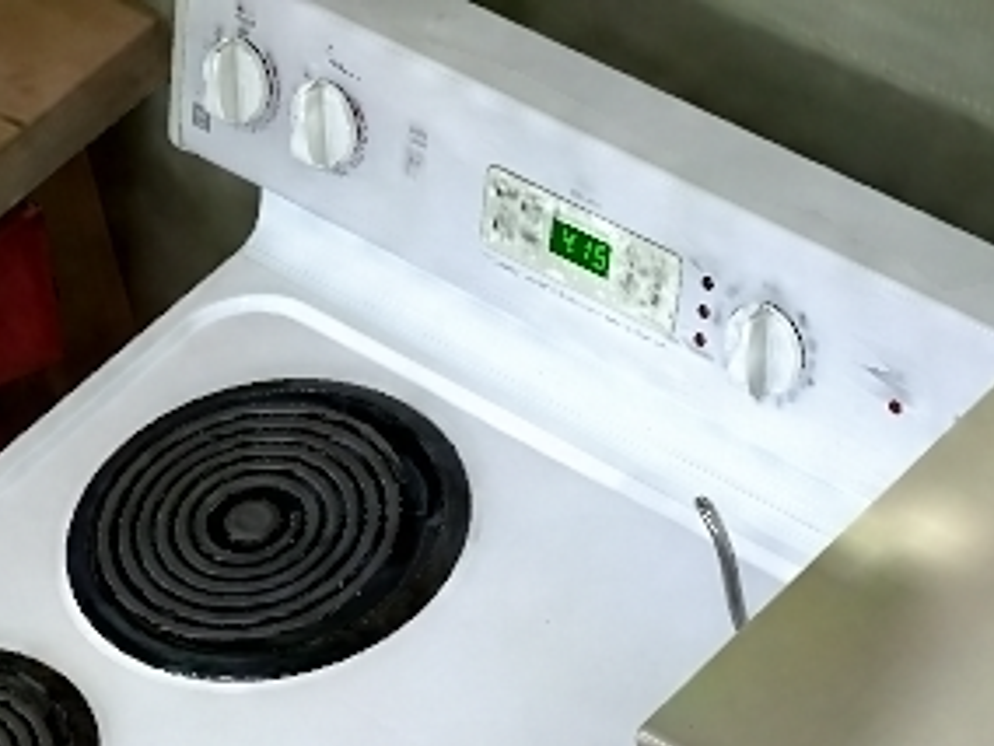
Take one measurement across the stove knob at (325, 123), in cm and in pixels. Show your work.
True span ~ 5.1 cm
Opposite edges: (325, 81), (325, 167)
Span in pixels = 167 - 81 = 86 px
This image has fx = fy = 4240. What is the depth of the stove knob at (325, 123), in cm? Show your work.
Depth = focal length * true span / span in pixels = 4240 * 5.1 / 86 = 251.4 cm
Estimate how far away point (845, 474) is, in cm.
232.2
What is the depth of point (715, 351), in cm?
235.7
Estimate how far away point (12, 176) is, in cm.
284.2
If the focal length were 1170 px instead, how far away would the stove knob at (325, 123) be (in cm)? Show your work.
Depth = focal length * true span / span in pixels = 1170 * 5.1 / 86 = 69.4 cm
